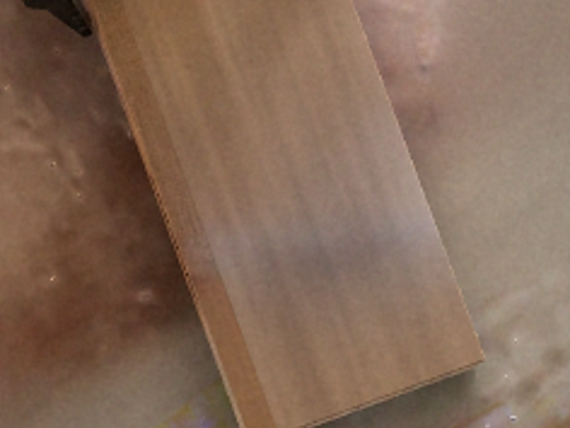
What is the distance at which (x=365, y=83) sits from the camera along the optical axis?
1085mm

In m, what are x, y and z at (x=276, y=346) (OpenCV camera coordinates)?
(-0.003, 0.042, 1.073)

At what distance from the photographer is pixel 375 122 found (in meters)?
1.083

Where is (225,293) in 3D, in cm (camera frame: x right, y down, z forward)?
(-1.9, 2.5, 107.4)

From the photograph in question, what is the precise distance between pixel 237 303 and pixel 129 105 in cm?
7.3

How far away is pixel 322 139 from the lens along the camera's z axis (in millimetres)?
1082

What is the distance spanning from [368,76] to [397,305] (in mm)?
75

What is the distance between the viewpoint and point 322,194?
1080mm

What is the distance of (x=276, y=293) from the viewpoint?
3.527 ft

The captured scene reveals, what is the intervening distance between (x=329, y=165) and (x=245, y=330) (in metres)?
0.060

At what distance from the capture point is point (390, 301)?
1076 millimetres

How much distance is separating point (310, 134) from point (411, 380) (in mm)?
86

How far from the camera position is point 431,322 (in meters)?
1.076

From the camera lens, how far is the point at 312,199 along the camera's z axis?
1079 millimetres

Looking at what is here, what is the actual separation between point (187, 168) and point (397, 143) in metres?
0.068

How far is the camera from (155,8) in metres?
1.084

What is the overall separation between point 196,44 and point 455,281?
4.45 inches

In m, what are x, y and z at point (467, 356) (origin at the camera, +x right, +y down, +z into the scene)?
(0.059, 0.046, 1.075)
